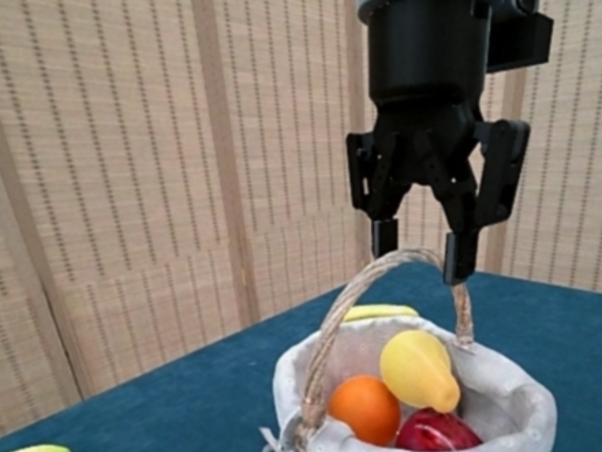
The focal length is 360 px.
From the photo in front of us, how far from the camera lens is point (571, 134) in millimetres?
964

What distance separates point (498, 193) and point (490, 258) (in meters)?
1.104

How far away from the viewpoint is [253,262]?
1255 millimetres

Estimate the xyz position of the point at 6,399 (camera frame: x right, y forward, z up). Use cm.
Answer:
(-67.7, 90.3, -41.5)

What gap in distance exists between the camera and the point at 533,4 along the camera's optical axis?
25.2cm

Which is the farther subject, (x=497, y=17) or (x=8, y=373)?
(x=8, y=373)

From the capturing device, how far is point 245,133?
47.32 inches

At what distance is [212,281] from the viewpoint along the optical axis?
118.3 centimetres

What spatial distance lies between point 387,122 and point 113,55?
946 mm

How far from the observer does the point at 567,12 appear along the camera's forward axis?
95.6 centimetres

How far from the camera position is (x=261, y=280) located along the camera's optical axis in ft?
4.188

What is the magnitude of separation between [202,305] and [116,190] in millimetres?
393

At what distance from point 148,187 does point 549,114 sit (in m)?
1.122

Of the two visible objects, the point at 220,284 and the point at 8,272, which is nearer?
the point at 8,272

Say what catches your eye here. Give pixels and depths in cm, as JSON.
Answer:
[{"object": "yellow fruit", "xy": [411, 372], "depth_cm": 29.8}]

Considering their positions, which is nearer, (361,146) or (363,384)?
(361,146)

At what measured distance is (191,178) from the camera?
1.129 metres

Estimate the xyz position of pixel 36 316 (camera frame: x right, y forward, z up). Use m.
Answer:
(-0.614, 0.940, -0.227)
